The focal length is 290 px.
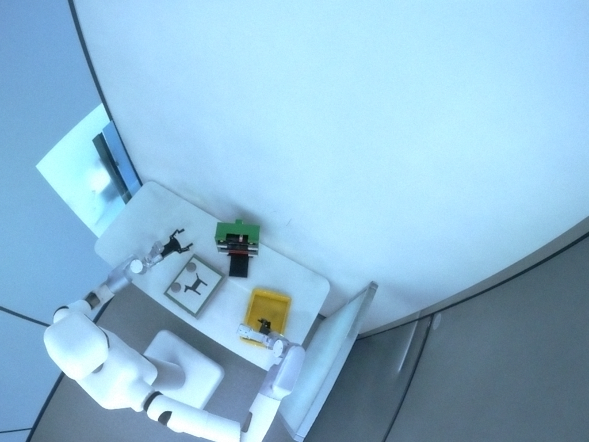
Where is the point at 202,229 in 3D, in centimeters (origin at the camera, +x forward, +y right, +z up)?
(145.7, -47.1, -4.6)

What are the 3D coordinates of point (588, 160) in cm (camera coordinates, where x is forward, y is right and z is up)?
(36.5, 58.7, 12.1)

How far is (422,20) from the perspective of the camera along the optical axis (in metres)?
0.383

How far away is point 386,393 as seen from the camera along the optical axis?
1032mm

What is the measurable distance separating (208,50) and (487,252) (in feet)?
3.134

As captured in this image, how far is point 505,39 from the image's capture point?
0.327m

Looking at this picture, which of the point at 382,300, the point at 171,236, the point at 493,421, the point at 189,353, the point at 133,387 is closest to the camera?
the point at 493,421

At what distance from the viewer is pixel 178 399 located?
4.633ft

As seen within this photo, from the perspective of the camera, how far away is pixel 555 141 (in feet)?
1.291

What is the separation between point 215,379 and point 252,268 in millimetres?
761

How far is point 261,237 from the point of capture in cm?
142.1

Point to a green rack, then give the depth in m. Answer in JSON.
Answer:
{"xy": [239, 258], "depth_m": 1.401}

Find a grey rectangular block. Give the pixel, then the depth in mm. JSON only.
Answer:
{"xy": [187, 284], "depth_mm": 1255}

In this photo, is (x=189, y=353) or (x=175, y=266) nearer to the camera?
(x=175, y=266)

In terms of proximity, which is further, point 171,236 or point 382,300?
point 382,300

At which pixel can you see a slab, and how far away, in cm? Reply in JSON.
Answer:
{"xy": [221, 283], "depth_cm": 129.5}

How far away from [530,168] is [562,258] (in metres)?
0.247

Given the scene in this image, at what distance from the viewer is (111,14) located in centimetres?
65.5

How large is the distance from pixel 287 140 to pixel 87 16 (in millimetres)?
909

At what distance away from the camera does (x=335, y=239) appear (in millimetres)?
1088
